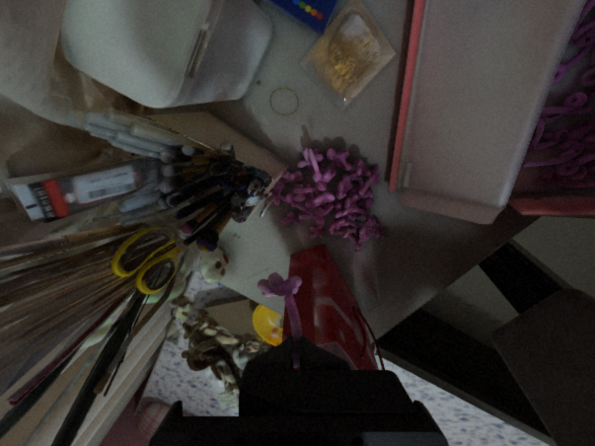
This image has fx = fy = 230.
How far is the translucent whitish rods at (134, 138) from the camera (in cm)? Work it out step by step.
Actual size ~ 3.5 cm
Edges: (131, 152), (141, 117)
Size in the image = sqrt((141 - 131)**2 + (152 - 117)**2) = 36 px
Depth = focal length * actual size / size in the image = 230 * 3.5 / 36 = 22.4 cm
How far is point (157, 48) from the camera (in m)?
0.183
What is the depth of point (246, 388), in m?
0.097
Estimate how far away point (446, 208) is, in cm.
32.5
